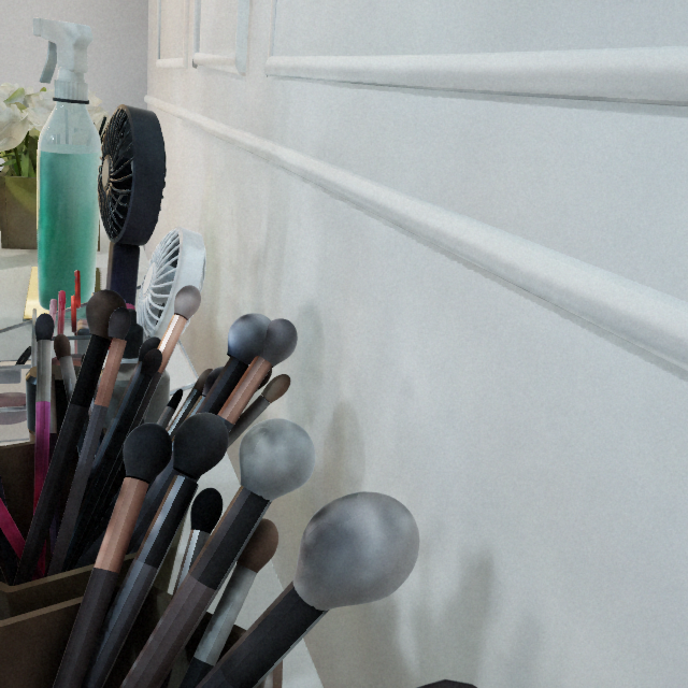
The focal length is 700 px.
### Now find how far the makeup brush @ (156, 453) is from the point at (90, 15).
In the real scene, the point at (90, 15) and the makeup brush @ (156, 453) are separated by 2163 mm, point to point.

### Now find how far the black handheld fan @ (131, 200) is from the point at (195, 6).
In the real scene, the point at (195, 6) and the black handheld fan @ (131, 200) are separated by 904 mm, point to point.

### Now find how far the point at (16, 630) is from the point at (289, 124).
In the real scene, the point at (289, 124) and the point at (16, 630) are separated by 630 mm, point to point.

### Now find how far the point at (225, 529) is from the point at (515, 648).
In the real scene, the point at (515, 648) and the point at (225, 529) are separated by 239 mm, point to point.

